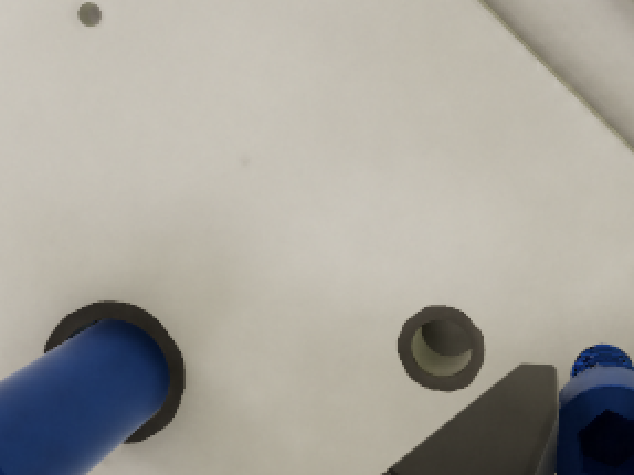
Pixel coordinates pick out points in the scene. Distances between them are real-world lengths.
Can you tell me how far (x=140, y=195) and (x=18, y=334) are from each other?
0.029 meters

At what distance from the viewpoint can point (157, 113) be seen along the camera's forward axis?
0.145 metres

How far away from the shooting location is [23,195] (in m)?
0.152

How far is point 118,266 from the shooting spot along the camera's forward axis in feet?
0.495

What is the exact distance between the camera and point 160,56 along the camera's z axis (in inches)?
5.62

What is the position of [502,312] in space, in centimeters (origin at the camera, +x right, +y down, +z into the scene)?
(2.6, 1.1, 13.7)

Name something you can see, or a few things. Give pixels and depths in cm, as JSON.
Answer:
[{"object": "small blue fastener", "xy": [599, 403], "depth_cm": 9.6}, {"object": "blue peg", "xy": [43, 440], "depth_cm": 12.1}]

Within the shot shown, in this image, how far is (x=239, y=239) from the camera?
5.72 inches

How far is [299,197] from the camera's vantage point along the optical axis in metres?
0.142

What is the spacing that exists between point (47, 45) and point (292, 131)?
0.121 ft

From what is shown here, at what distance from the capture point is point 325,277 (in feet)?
0.469

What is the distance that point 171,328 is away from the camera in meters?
0.151

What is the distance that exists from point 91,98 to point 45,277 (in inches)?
1.09

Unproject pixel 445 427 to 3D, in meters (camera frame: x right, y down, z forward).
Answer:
(0.011, 0.016, 0.082)
